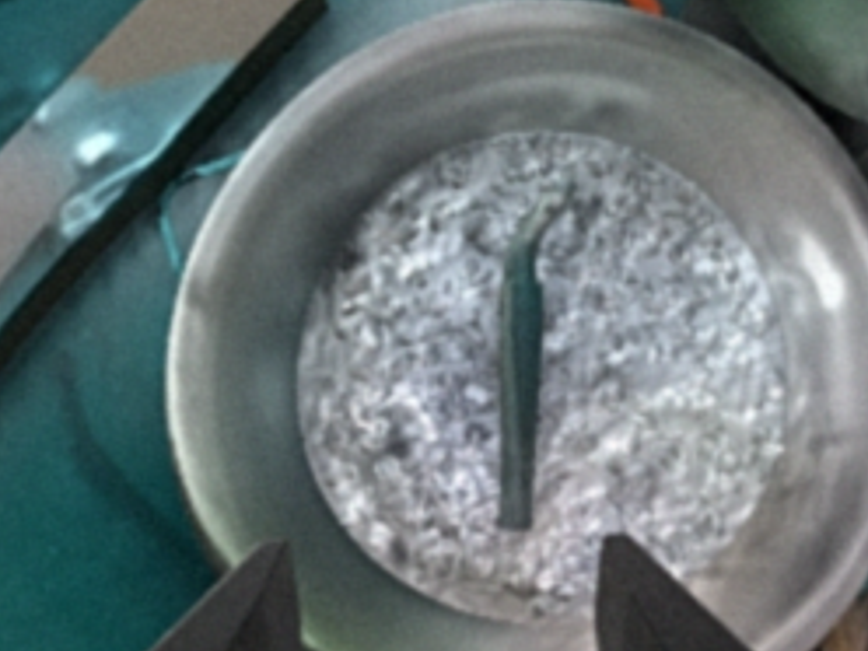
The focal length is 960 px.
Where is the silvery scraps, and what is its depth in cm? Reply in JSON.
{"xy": [407, 348], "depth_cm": 18.4}
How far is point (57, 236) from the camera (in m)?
0.181
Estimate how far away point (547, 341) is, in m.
0.183
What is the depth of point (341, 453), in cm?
18.0
